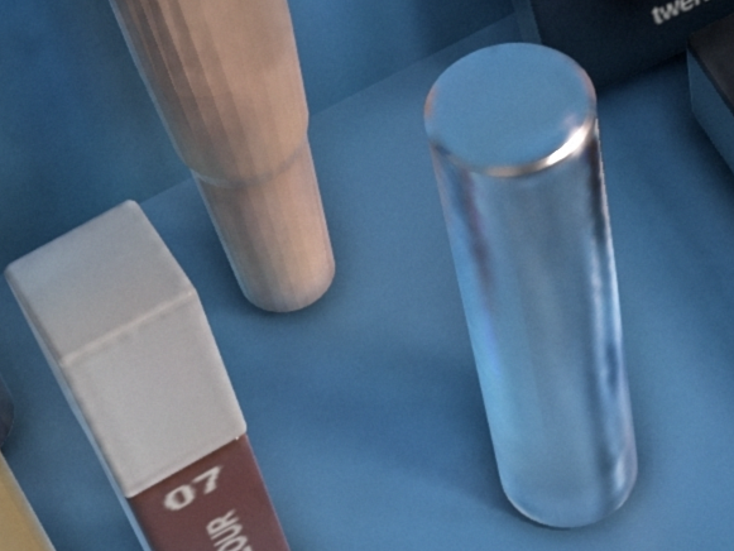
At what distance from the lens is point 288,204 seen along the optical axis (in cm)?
27.7

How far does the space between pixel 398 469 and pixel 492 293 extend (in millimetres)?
55

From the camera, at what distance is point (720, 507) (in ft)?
0.882

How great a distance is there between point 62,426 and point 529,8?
8.6 centimetres

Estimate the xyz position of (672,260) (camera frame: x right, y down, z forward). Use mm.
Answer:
(41, -2, 292)

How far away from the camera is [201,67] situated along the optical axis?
251 millimetres

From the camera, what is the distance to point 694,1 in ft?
1.008

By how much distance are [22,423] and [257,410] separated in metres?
0.033

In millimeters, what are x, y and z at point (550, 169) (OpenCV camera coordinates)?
(18, -10, 213)

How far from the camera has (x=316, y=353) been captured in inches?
11.52

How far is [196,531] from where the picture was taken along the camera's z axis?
0.794 ft

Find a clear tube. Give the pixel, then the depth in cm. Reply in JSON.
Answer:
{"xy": [542, 152], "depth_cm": 21.3}

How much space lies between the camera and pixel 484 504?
27.4 cm

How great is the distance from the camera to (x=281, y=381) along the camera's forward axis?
291 mm

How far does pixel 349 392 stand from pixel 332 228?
0.092 feet
